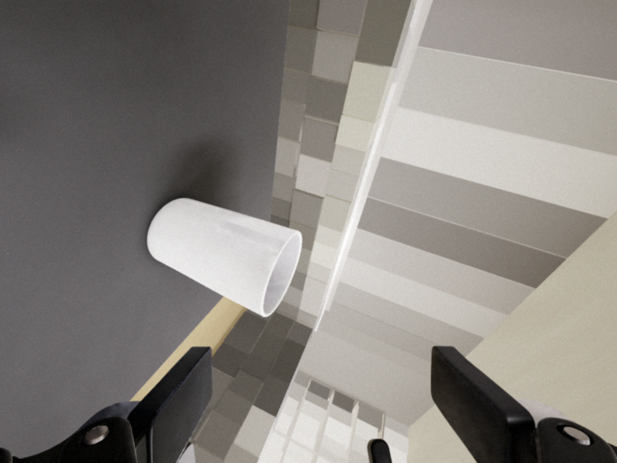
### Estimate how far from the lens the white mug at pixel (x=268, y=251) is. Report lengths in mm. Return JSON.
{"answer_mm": 196}

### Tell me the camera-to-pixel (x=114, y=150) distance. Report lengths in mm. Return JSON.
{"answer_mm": 174}

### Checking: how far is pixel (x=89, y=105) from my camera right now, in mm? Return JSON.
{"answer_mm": 152}

